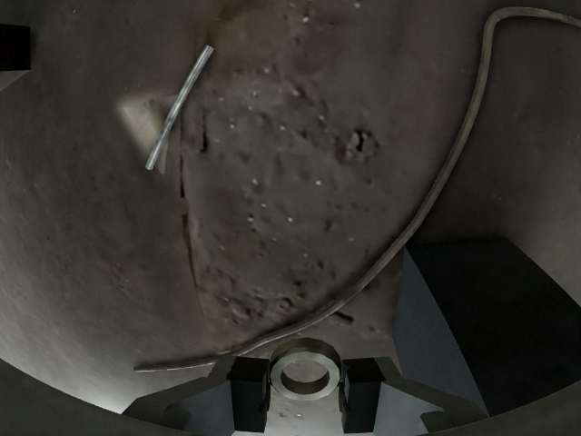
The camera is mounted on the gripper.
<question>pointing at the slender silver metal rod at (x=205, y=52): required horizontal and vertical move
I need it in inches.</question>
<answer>Left 3.6 inches and up 8.3 inches</answer>
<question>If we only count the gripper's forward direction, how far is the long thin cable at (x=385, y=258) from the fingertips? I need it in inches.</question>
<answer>Around 8.5 inches</answer>
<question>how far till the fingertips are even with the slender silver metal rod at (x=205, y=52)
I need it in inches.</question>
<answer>Around 5.6 inches</answer>
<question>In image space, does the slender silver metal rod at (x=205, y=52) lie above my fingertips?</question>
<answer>Yes</answer>
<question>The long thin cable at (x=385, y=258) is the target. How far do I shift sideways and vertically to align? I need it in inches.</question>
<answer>Right 3.4 inches and up 0.4 inches</answer>
